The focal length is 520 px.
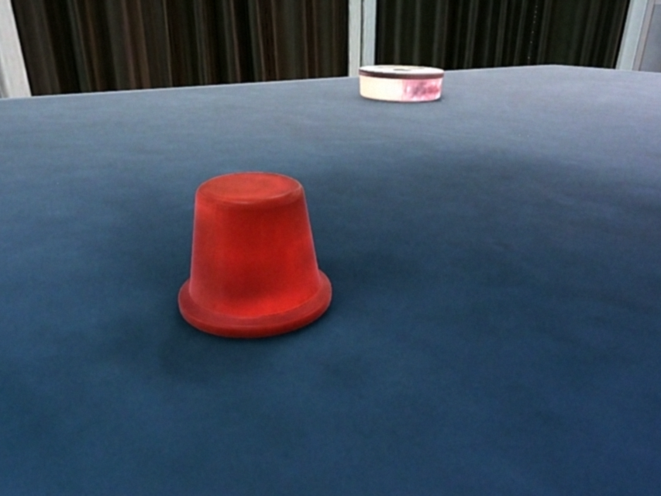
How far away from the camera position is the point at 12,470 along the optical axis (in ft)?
0.24

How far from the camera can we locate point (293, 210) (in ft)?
0.34

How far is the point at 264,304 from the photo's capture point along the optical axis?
104 mm

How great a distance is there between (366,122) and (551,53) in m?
0.87

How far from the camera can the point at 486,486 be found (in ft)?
0.23

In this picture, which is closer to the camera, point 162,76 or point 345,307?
point 345,307

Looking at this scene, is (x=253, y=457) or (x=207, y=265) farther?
(x=207, y=265)

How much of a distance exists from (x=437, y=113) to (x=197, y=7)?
437mm

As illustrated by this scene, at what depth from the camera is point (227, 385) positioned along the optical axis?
3.59 inches

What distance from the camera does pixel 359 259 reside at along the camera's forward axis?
0.456 ft

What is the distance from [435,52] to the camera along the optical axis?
929 mm

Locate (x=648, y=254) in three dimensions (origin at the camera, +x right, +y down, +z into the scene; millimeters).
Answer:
(90, 2, 142)

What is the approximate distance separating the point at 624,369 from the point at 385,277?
56 millimetres

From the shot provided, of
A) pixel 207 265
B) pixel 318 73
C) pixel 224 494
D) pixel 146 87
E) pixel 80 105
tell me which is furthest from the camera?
pixel 318 73

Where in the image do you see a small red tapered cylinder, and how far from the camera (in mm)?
[270,281], 103 mm

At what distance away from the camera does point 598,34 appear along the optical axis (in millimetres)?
1055

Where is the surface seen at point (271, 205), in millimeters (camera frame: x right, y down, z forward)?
(-11, -8, 100)
